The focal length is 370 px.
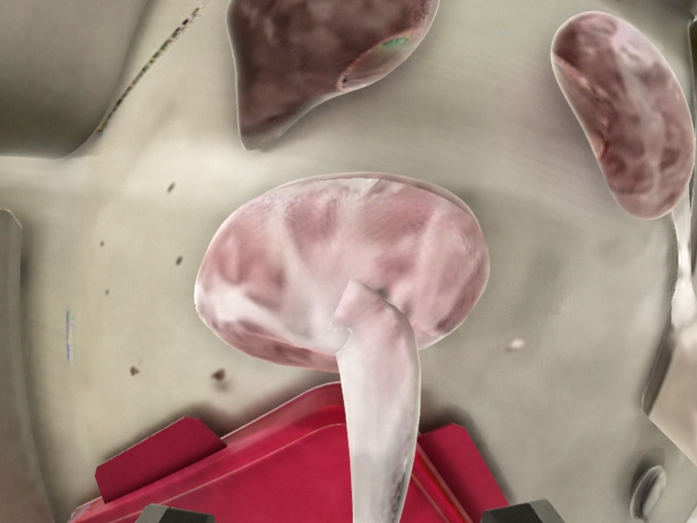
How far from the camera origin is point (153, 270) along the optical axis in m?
0.164

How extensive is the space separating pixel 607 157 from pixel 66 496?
38.2 centimetres

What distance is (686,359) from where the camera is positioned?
0.471 ft

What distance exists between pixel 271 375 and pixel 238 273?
0.078m

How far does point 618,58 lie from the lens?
0.350 ft

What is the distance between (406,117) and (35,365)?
0.255m

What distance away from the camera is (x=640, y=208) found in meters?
0.130

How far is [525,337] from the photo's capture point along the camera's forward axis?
0.170 m

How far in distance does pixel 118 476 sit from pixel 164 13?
0.862 ft

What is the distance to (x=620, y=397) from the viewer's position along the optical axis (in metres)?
0.175

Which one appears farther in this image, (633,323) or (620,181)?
(633,323)

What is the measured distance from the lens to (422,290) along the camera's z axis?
0.101 metres

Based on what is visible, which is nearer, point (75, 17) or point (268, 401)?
point (75, 17)

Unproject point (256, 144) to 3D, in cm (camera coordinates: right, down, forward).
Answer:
(-4.0, -5.1, 15.3)

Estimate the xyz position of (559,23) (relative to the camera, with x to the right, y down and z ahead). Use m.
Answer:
(0.118, -0.135, 0.157)

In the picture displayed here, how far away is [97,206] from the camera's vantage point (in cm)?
16.1

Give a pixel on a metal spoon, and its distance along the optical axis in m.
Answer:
(651, 494), 0.178 m
